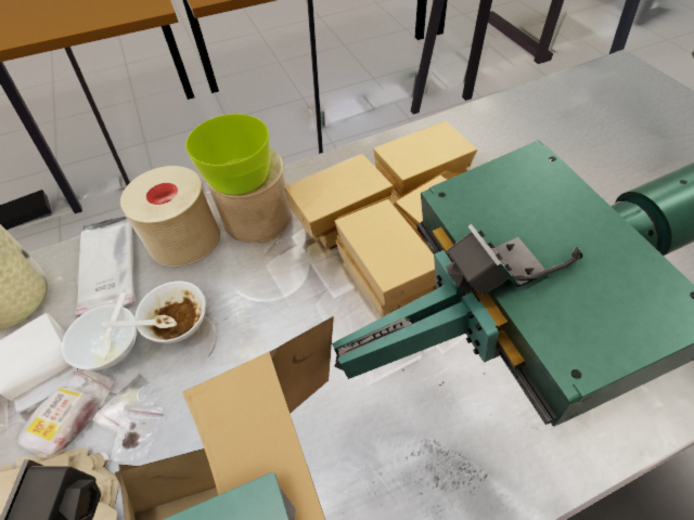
Kindly provide the distance between the white bowl at [190, 311] and the point at [510, 322]. Tell me briefly.
Estimated: 0.558 metres.

From where this photo was taken, how far away is the carton at [369, 230]? Answer in a sentence.
That's 0.653 metres.

Give the 3D distance separating the point at [12, 3] and the green bowl at [229, 151]. Answer in a sentence.
That's roughly 1.295 metres.

How far apart are the carton at [369, 230] and the tan cylinder container at [198, 236] in real space, point to point? Tell me briefly.
About 0.285 metres.

